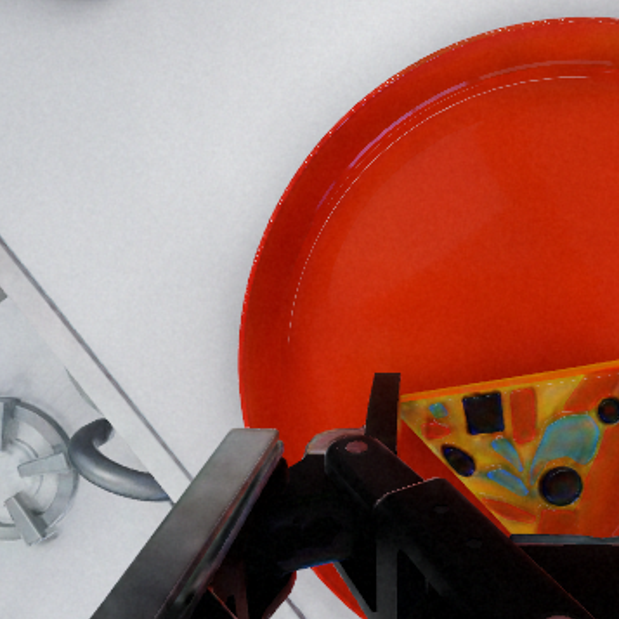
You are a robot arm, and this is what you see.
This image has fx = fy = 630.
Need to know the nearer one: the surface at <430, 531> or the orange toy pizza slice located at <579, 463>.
The surface at <430, 531> is closest.

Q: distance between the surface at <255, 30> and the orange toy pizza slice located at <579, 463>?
Best guess: 153 mm.

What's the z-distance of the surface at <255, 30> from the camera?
The camera is 195 mm from the surface at <255, 30>.

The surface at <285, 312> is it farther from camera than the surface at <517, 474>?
yes

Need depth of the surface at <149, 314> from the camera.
The surface at <149, 314> sits about 203 mm away.

